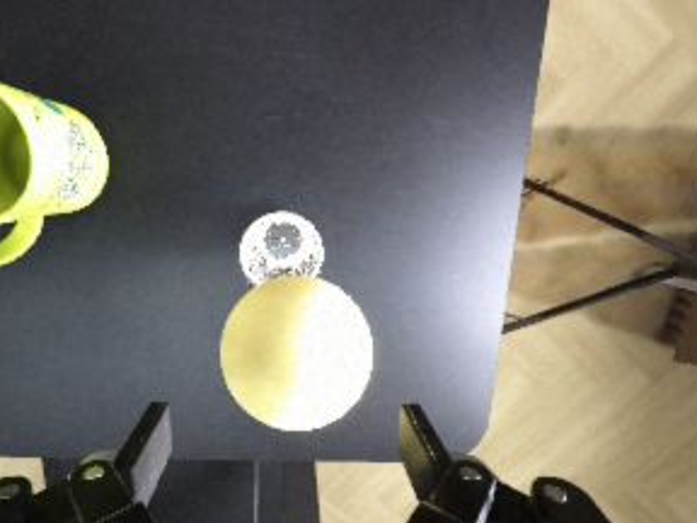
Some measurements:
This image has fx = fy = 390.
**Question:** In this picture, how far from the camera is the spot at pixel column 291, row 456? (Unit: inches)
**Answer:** about 14.5 in

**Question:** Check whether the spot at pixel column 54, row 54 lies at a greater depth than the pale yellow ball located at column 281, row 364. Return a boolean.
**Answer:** true

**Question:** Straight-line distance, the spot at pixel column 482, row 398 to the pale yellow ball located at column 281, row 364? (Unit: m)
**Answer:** about 0.286 m

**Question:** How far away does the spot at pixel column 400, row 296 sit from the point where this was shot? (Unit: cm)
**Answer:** about 35.1 cm

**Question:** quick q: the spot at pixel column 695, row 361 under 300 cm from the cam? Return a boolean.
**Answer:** true

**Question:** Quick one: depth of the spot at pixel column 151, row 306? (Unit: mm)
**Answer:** about 317 mm

